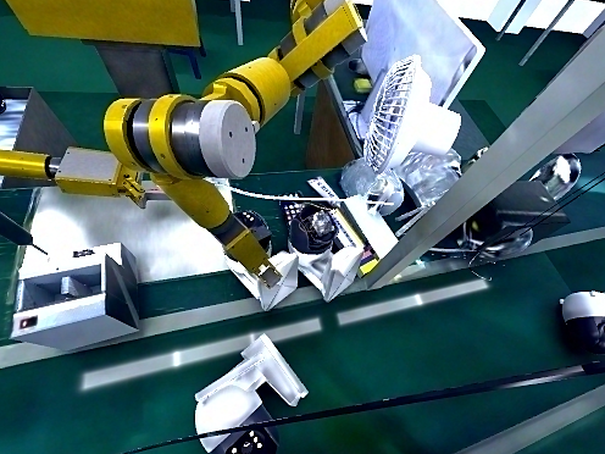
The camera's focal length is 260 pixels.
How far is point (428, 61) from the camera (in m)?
0.76
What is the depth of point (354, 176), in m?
0.85
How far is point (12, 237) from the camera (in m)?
0.49
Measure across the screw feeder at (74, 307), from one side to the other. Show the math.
Physical span ≈ 19.4 cm
Edge pixels: (64, 252), (81, 346)
Span in the image = √((81 − 64)² + (346 − 252)²) = 96 px
